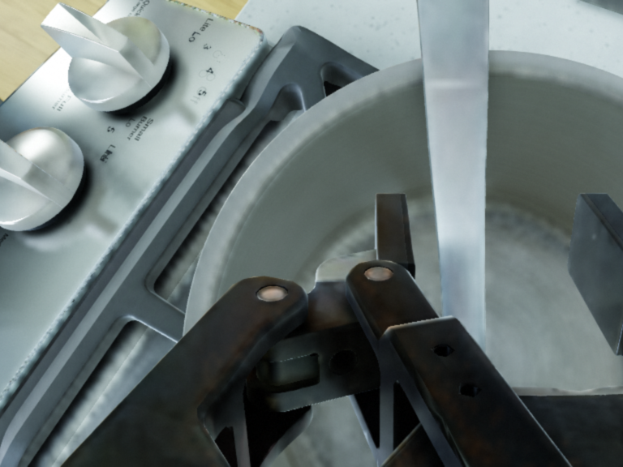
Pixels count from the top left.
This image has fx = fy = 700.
> Is the silver utensil at pixel (x=461, y=87) higher or lower than the gripper's aim point in the wrist camera, and by what distance in cm? Roughly is fine. Reply in plain English.
It's 2 cm up.
> Estimate the straight-line distance from the gripper tips to the range knob at pixel (x=141, y=67). (Unit: cm) Roughly is fine. Reply in plain English.
My estimate: 22 cm.
> to reach the spot at (x=44, y=303) do the jaws go right? Write 1 for yes and 0 for no.
0
> How far away does the silver utensil at pixel (x=461, y=87) sit from the point where this was shot in cm? Roughly is fine. Reply in plain English.
20 cm.
> Which one's closer to the fingers, the spot at (x=528, y=219) or the spot at (x=595, y=75)? Reply in plain English.
The spot at (x=595, y=75) — that one's closer.
